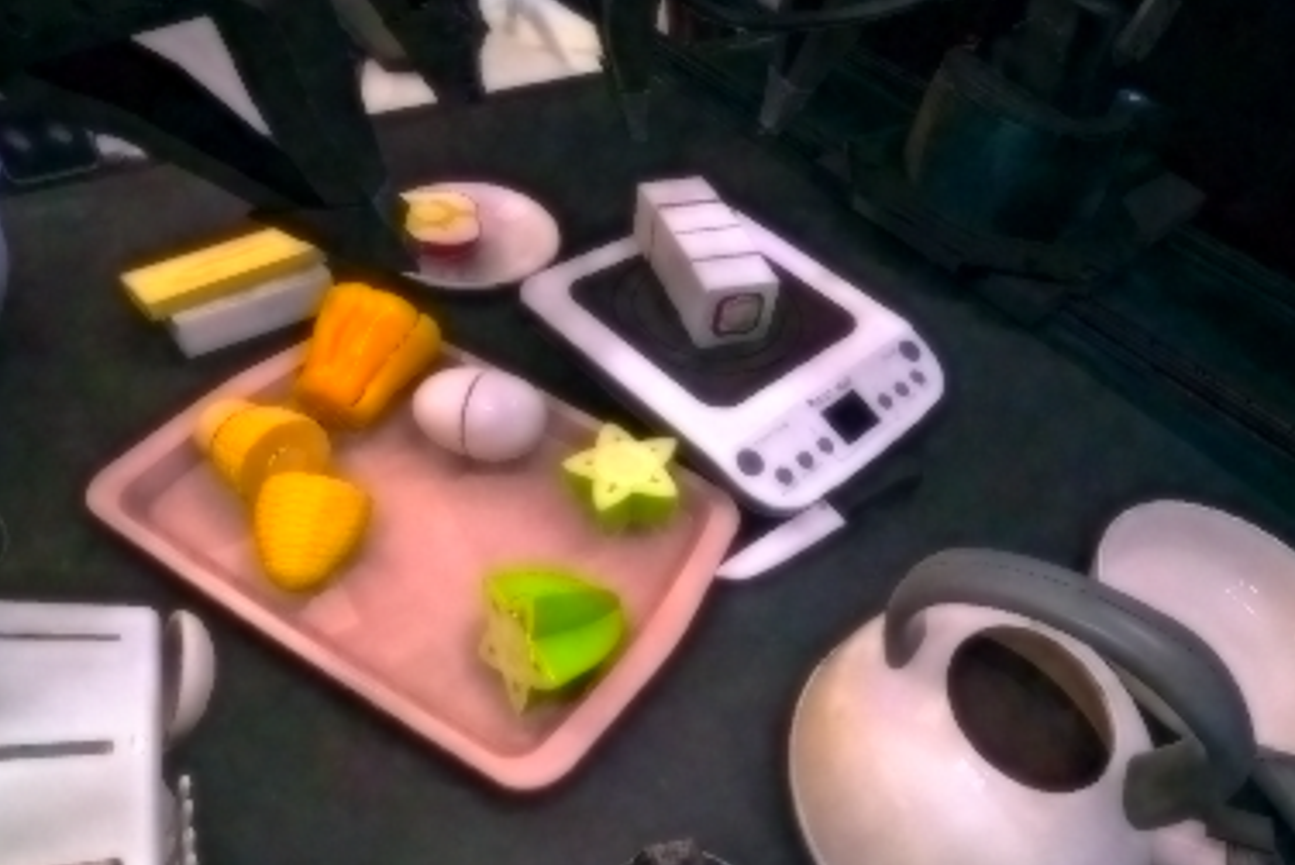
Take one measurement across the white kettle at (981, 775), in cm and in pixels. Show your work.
Physical size ≈ 13.7 cm
Edges: (799, 830), (1243, 697)
Apparent size = sqrt((1243 - 799)^2 + (830 - 697)^2) = 463 px
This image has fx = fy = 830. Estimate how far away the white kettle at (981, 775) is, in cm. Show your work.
Depth = focal length * physical size / apparent size = 830 * 13.7 / 463 = 24.6 cm
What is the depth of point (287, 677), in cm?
28.8
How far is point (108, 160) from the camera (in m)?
0.474
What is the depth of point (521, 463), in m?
0.370
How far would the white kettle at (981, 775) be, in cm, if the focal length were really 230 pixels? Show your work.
Depth = focal length * physical size / apparent size = 230 * 13.7 / 463 = 6.8 cm
